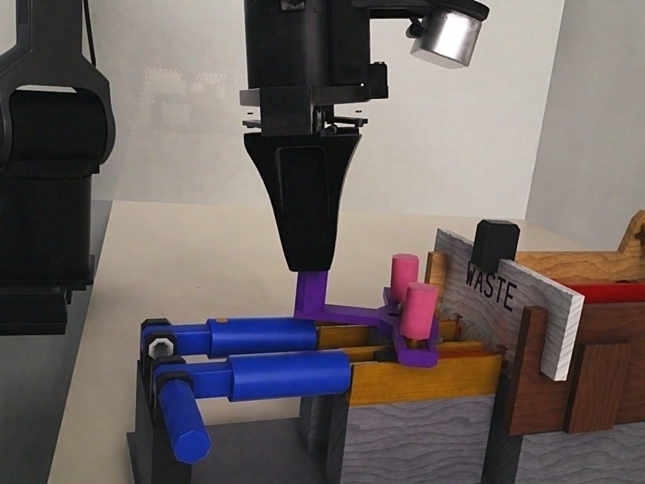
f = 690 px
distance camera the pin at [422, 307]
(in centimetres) Roughly 33.9 cm from the viewpoint.
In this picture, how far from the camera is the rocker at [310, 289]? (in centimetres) Maybe 36.4 cm.
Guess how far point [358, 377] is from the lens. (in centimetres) Point [358, 377] sits about 33.5 cm away.
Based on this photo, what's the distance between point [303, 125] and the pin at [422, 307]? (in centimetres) Just about 11.8 cm.
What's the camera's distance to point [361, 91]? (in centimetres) Its depth is about 33.0 cm.
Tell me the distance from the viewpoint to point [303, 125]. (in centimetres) It's about 27.2 cm away.
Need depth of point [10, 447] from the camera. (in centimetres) Point [10, 447] sits about 112.2 cm away.
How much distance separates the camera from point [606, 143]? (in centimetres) About 100.7 cm.
